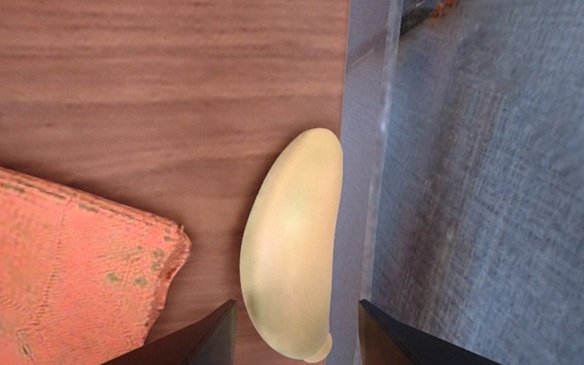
Query: What offset, measured in the gripper's frame, separates the fingertips from the surface at [32, 337]? Round it.
Result: 9 cm left, 1 cm down and 1 cm forward to get there.
Query: Report the horizontal and vertical correction that brings the gripper in line with the surface at [36, 347]. Round it.
Result: Correction is 9 cm left and 1 cm down.
Query: What move do the gripper fingers need, in their own frame, to reach the surface at [74, 350]? Round it.
Result: Shift 8 cm left, 2 cm down and 1 cm forward.
Query: camera to the surface at [36, 347] distance pls
Round it.
Result: Maybe 16 cm.
